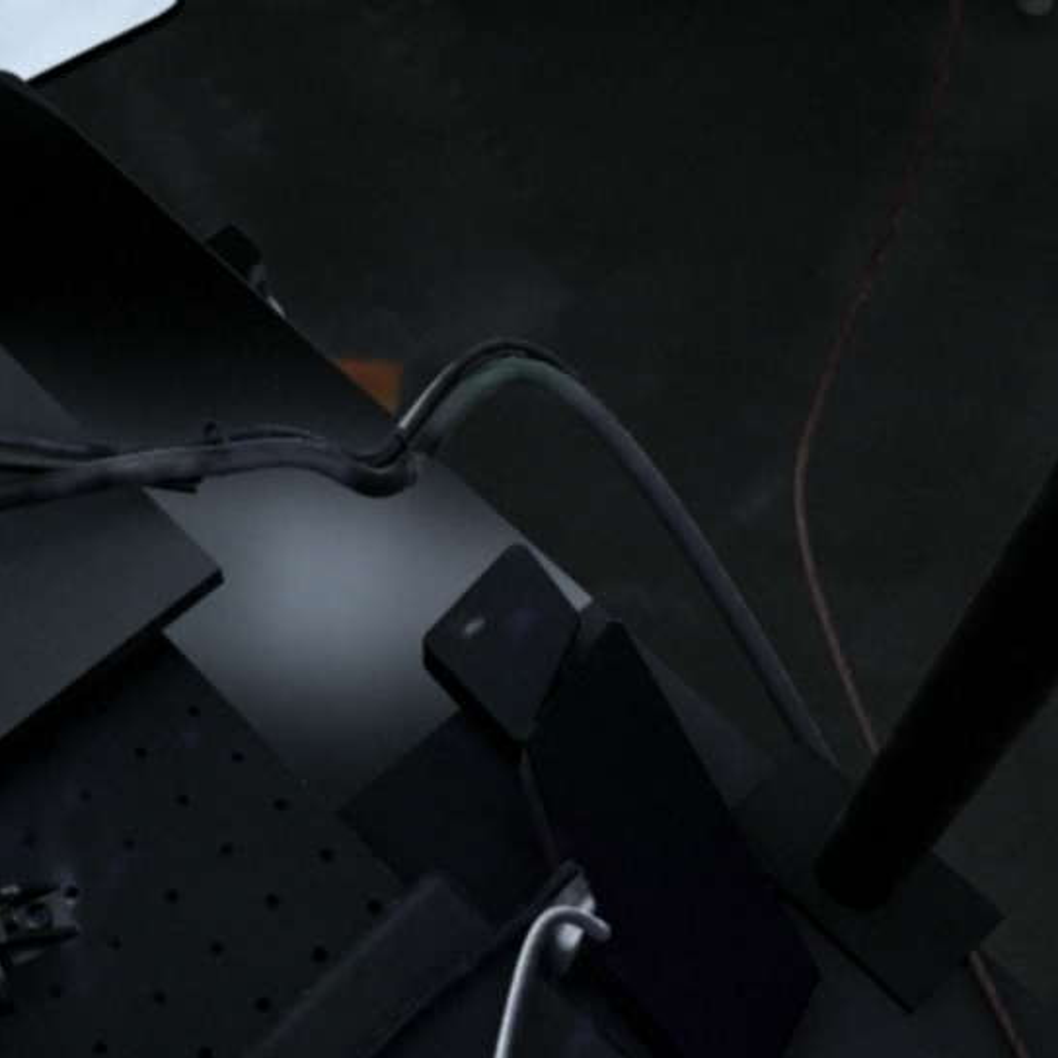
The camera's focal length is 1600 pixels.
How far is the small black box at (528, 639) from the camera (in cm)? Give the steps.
Actual span ≈ 5.8 cm
Edge pixels: (459, 709), (568, 600)
Span in pixels = sqrt((568 - 459)^2 + (709 - 600)^2) = 154 px
Distance = focal length * actual span / span in pixels = 1600 * 5.8 / 154 = 60.3 cm
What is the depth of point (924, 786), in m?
0.465
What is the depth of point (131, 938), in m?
0.558
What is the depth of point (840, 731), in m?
1.384
